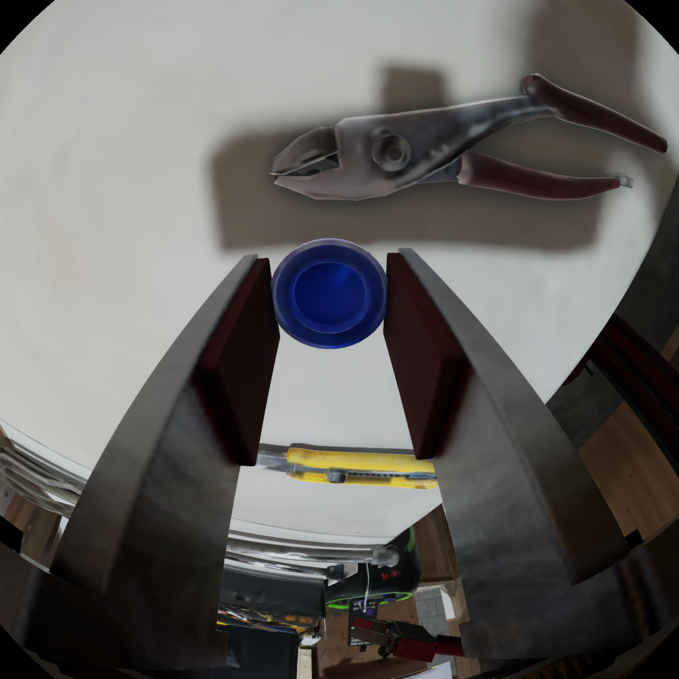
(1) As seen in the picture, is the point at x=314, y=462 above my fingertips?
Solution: No.
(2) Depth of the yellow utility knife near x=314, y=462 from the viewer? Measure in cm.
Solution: 21.0cm.
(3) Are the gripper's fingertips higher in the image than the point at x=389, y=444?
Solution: Yes.
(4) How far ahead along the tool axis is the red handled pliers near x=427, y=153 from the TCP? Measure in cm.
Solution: 6.0cm.
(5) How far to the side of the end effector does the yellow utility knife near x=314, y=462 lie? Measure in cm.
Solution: Left 1.4cm.
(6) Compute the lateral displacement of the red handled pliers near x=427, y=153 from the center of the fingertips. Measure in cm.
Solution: Right 4.1cm.
